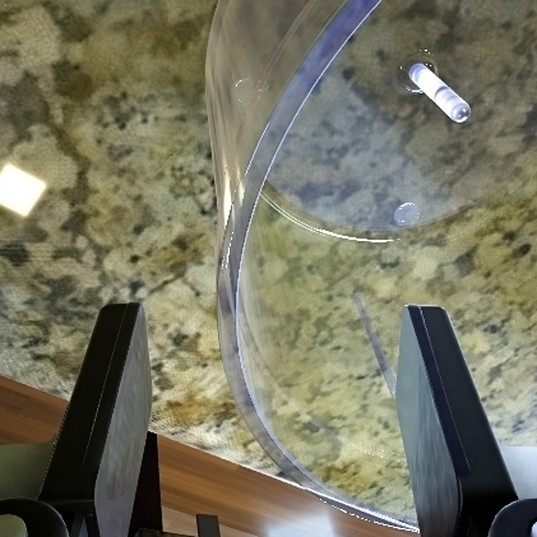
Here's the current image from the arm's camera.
### How far apart are the jaw tips and pixel (9,70) (centimeters)?
11.4

### How far apart are the jaw tips and pixel (154,362) (centimeters)?
13.8

